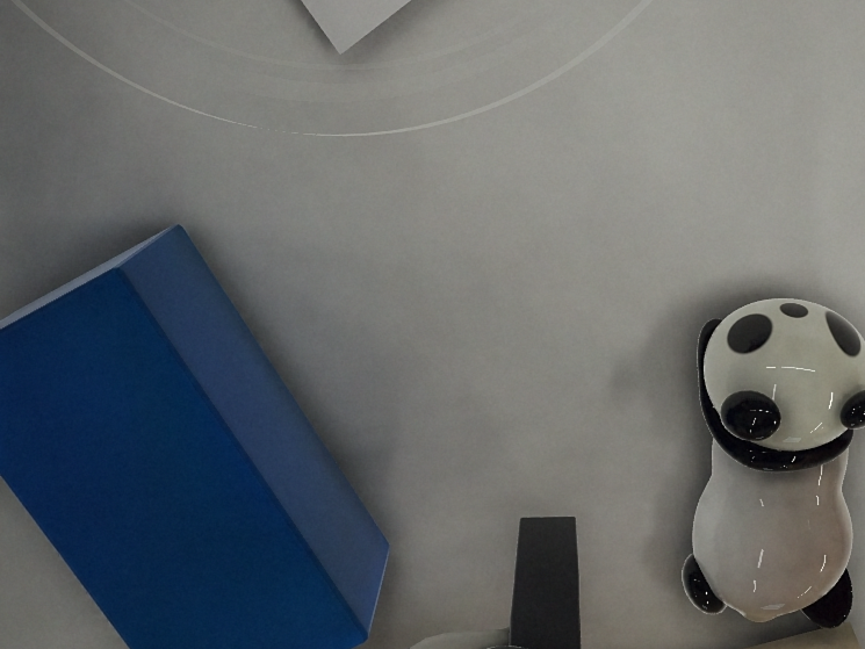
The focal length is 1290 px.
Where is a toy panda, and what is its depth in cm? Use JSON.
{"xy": [786, 394], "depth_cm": 17.6}
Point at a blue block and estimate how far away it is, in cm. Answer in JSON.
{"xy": [192, 572], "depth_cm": 17.3}
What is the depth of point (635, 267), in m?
0.192
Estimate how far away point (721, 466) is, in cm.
19.4
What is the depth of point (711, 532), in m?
0.195
